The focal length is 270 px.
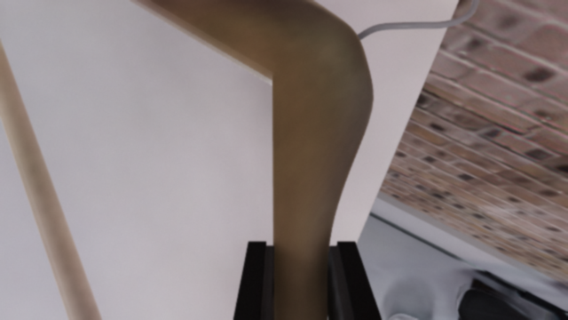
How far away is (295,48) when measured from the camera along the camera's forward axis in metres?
0.118

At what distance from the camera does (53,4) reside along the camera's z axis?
220mm

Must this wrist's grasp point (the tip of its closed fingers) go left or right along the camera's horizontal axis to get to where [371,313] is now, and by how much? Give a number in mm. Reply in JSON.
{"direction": "right", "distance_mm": 18}

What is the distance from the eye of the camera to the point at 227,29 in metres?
0.120

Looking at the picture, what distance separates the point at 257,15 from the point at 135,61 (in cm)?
13.8

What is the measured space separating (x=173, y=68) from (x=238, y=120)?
67 mm

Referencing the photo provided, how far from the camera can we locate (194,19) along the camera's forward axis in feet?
0.398

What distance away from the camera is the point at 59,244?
0.334 ft

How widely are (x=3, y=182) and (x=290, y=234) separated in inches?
8.25

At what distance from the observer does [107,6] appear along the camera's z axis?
222 millimetres

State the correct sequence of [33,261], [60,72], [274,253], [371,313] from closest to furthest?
[371,313]
[274,253]
[33,261]
[60,72]

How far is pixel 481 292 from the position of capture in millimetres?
1539

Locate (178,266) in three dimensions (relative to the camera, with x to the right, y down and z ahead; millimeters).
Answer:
(-69, 69, 175)

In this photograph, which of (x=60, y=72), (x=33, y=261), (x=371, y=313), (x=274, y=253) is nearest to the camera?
(x=371, y=313)

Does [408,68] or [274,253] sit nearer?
[274,253]

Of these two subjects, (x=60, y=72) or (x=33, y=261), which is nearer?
(x=33, y=261)

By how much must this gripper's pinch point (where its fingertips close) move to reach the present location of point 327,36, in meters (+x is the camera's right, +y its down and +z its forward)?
(0.013, -0.097, 0.014)

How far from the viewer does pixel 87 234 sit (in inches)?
6.98

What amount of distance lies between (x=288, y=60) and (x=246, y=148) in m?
0.094

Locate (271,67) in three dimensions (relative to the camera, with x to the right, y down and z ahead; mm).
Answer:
(-6, -40, 116)

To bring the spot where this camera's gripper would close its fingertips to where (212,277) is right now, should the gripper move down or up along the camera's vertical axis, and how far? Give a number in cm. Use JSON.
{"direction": "down", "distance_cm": 3.4}

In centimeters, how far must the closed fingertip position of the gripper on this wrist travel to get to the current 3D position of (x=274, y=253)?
1.5

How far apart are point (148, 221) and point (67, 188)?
0.061m

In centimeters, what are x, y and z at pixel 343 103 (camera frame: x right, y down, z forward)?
(2.5, -2.4, 11.2)

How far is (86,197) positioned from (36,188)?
3.40 inches

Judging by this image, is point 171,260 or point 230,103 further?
point 230,103

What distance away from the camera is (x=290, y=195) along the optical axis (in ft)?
0.340
